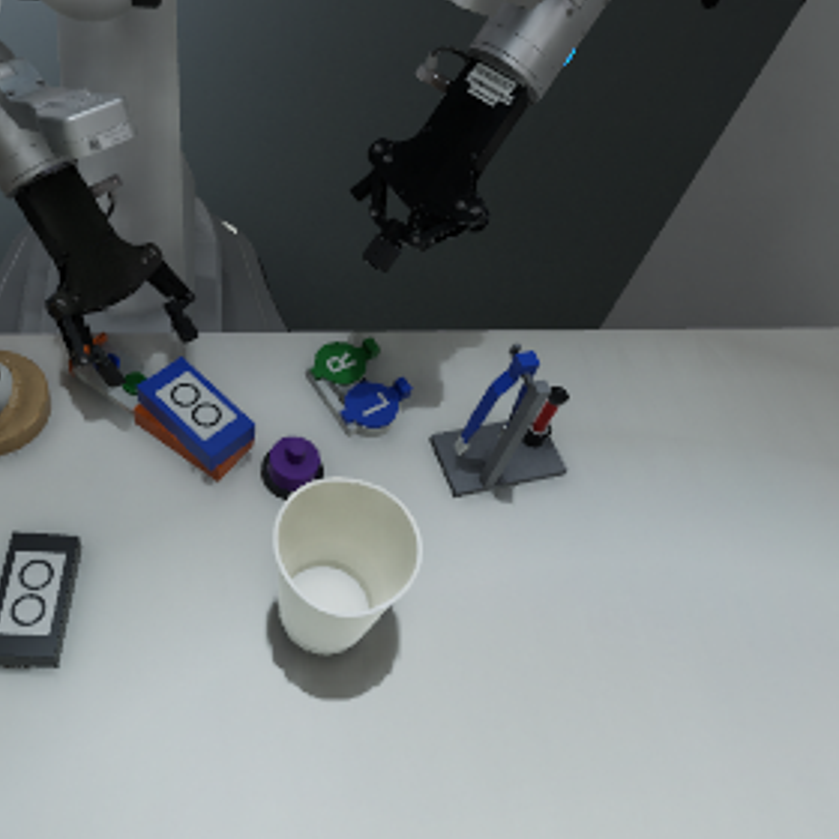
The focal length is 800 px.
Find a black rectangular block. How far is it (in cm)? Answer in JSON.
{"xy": [40, 561], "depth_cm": 53.1}
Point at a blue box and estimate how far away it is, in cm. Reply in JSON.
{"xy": [217, 415], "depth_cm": 59.3}
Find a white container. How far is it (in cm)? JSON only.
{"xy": [322, 600], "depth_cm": 55.8}
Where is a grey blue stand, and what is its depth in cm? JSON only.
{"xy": [486, 450], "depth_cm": 64.7}
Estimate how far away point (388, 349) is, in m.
0.706
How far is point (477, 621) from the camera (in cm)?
57.1
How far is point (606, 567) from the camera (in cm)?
61.0
